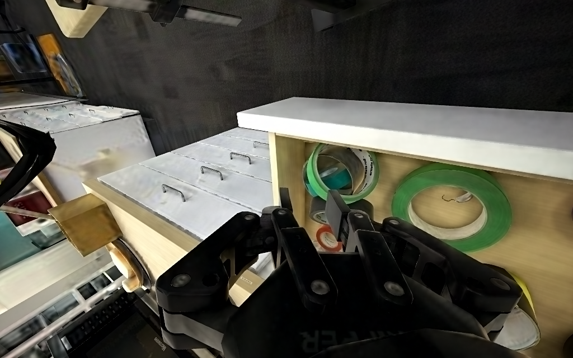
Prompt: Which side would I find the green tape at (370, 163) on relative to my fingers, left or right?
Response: Right

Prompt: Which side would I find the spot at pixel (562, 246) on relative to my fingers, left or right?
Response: Right

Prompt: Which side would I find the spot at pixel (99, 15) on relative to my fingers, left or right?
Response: Left

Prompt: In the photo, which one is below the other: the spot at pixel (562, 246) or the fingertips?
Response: The spot at pixel (562, 246)

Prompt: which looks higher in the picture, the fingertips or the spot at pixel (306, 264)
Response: The fingertips

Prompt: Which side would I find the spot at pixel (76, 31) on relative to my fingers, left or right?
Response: Left

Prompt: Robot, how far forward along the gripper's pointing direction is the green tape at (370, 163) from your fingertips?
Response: ~12.2 centimetres

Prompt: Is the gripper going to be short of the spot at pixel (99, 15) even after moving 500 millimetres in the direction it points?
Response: No

